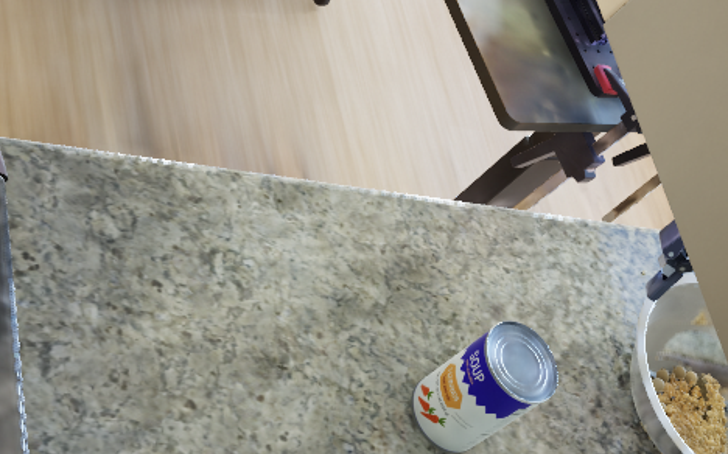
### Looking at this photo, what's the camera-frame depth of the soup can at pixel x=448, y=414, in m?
approximately 1.08 m

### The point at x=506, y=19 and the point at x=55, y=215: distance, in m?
approximately 0.75 m

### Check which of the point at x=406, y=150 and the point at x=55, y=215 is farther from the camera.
the point at x=406, y=150

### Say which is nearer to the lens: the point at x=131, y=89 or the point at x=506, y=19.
the point at x=506, y=19

